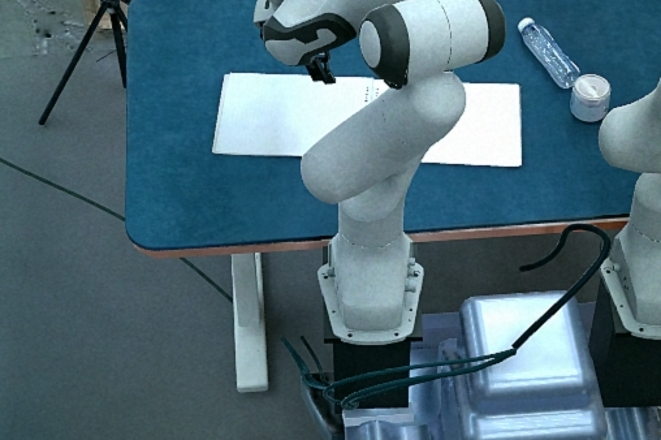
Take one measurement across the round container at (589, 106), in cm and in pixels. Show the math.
Actual size ≈ 7.2 cm
Edges: (570, 104), (607, 109)
Apparent size = √((607 − 570)² + (109 − 104)²) = 37 px
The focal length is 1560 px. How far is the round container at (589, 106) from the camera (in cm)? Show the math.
Distance from the camera = focal length × actual size ÷ apparent size = 1560 × 7.2 ÷ 37 = 303.6 cm
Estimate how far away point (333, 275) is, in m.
2.721
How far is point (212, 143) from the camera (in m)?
2.995
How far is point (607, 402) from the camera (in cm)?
295.9
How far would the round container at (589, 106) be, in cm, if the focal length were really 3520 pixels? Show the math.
Distance from the camera = focal length × actual size ÷ apparent size = 3520 × 7.2 ÷ 37 = 685.0 cm
